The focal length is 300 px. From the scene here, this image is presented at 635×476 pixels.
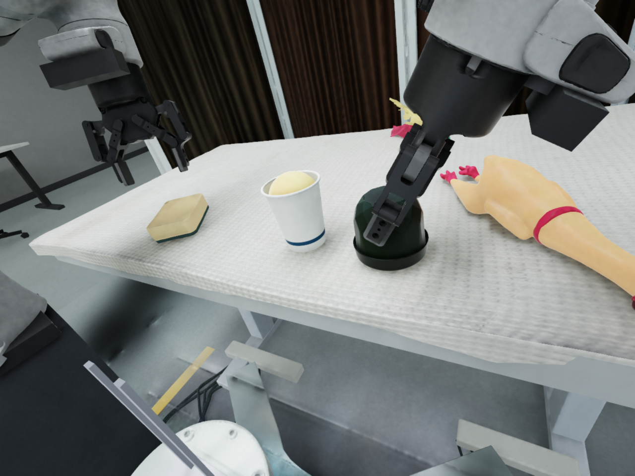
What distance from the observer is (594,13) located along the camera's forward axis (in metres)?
0.155

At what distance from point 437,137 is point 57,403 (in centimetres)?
51.8

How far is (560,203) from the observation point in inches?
11.30

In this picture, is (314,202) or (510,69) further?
(314,202)

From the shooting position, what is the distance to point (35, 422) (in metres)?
0.355

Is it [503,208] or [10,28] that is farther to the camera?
[10,28]

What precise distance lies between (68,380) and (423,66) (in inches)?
20.37

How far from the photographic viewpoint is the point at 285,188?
1.104 ft

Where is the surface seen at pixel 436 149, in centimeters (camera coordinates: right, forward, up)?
(8.9, 22.2, 6.6)

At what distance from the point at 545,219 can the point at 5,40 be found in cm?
68.1

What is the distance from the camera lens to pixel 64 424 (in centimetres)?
37.9

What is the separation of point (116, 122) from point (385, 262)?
43.6 centimetres

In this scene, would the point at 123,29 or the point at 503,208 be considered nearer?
the point at 503,208

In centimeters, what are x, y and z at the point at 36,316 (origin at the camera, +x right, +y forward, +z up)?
(-33.9, 35.9, -9.4)

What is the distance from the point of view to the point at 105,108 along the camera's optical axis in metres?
0.440

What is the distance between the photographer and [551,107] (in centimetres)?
17.7

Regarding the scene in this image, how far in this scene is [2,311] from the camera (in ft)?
1.077
